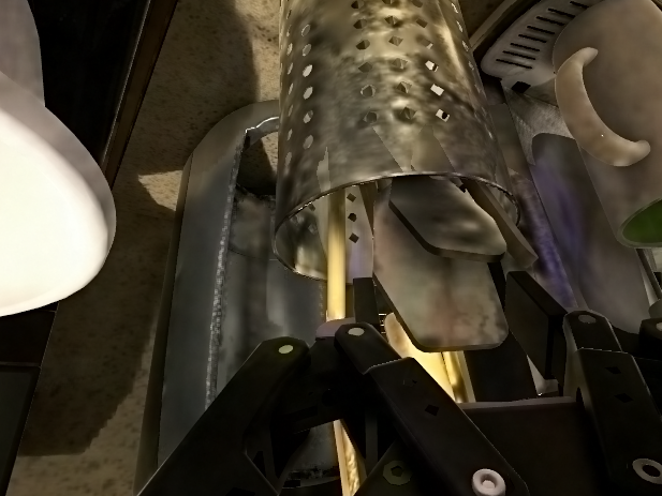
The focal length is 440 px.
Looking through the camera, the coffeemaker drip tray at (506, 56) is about 30.5cm away.
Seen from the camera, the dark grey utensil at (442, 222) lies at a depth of 14.0cm.
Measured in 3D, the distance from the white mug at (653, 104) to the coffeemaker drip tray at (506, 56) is 11.6cm.
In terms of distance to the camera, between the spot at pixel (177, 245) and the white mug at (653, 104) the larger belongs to the spot at pixel (177, 245).
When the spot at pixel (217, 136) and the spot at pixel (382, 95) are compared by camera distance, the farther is the spot at pixel (217, 136).
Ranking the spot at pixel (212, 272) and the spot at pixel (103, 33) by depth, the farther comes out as the spot at pixel (212, 272).
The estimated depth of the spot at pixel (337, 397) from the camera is 12.2cm.
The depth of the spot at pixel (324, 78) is 20.0cm.
